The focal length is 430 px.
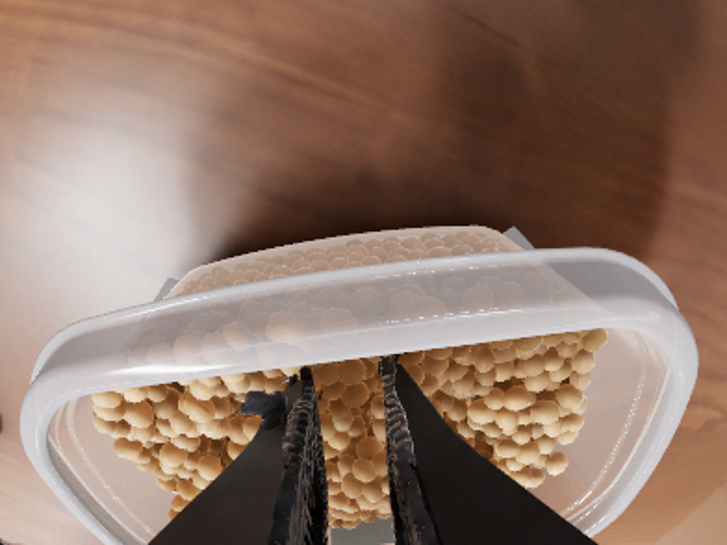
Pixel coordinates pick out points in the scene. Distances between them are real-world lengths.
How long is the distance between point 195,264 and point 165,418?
5.6cm

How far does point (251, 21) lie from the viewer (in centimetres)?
10.0

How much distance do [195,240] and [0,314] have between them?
0.107 meters

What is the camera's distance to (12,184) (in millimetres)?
113

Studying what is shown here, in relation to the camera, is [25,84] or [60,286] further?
[60,286]

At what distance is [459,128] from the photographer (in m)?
0.120

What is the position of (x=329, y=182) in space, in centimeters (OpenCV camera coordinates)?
(-1.0, -2.7, 12.5)

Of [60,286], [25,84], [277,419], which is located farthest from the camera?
[60,286]

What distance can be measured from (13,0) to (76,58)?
36 millimetres

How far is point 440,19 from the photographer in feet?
0.341

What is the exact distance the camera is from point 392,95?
114mm

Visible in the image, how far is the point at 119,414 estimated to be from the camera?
86mm

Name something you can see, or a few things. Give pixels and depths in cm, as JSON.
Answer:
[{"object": "soybean handful", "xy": [570, 406], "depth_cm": 10.5}]

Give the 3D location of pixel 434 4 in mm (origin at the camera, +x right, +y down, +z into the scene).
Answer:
(21, -75, 102)

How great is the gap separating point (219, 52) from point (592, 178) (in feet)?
0.410

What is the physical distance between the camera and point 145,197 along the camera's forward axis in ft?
0.399

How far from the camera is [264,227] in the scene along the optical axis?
13.0 centimetres
